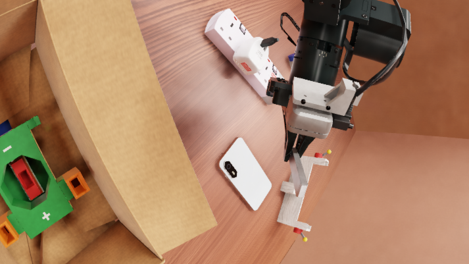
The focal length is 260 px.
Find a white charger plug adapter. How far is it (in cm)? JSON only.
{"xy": [247, 54], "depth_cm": 39.3}
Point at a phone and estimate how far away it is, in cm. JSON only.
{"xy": [231, 164], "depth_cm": 45.6}
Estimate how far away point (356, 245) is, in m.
0.553
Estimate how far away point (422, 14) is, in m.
0.488
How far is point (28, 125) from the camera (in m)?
0.191
